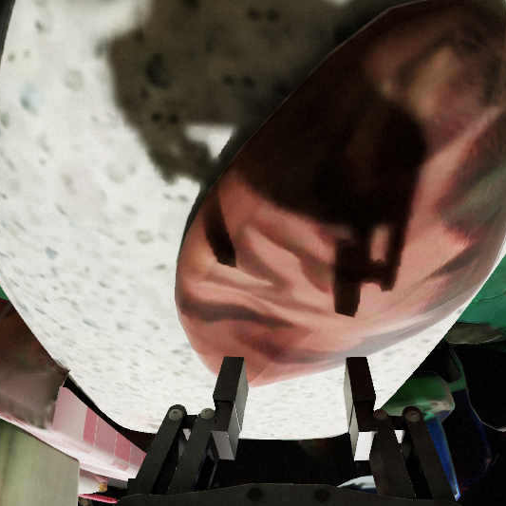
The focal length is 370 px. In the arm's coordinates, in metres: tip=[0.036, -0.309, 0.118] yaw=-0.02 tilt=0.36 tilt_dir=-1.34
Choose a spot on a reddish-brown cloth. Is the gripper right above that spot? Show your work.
Reddish-brown cloth: pixel (306, 206)
Where the gripper would land: (288, 298)
Offset right in the picture ≈ 0.007 m
Offset up in the picture ≈ 0.054 m
Picture right, in the arm's axes = (cos(yaw), sin(yaw)) = (cos(-0.02), sin(-0.02)) = (1.000, -0.020)
Picture up, in the arm's axes = (-sin(yaw), cos(yaw)) = (0.020, 1.000)
Move = offset right × picture right + offset up × picture up = 0.007 × (1.000, -0.020) + 0.054 × (0.020, 1.000) = (0.008, 0.054) m
Target = tip + move = (0.036, -0.309) + (0.008, 0.054) = (0.044, -0.255) m
Length of the move = √(0.008² + 0.054²) = 0.055 m
Lined up (within 0.02 m)? 0.055 ≥ 0.02, so no
